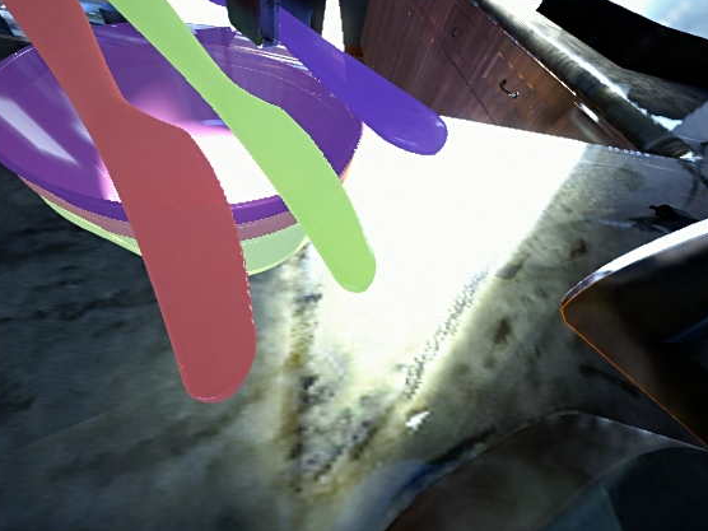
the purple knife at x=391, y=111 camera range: 6 centimeters
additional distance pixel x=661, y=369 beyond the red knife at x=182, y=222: 3 centimeters
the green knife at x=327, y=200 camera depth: 6 centimeters
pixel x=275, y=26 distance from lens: 7 centimeters
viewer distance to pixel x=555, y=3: 71 centimeters
